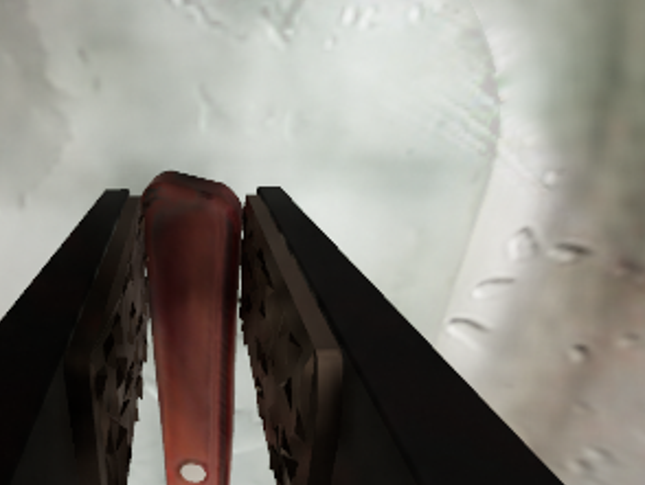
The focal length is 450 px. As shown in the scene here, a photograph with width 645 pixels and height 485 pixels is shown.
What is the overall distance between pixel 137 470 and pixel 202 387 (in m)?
0.085

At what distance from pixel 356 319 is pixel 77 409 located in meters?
0.024

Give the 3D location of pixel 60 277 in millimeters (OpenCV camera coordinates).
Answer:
(-27, 4, 40)

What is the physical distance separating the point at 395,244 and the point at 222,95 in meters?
0.058

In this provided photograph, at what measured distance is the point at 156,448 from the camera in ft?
0.450

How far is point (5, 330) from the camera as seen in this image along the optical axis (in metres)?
0.031

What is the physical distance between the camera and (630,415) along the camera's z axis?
132 mm

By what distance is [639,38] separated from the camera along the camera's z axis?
0.112 metres

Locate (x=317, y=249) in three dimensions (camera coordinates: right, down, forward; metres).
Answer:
(-0.002, 0.001, 0.054)

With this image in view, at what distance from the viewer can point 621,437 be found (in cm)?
13.3

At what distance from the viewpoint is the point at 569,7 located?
11.0 cm

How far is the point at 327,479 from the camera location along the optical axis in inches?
1.58

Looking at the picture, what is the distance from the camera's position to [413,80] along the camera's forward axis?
0.362ft
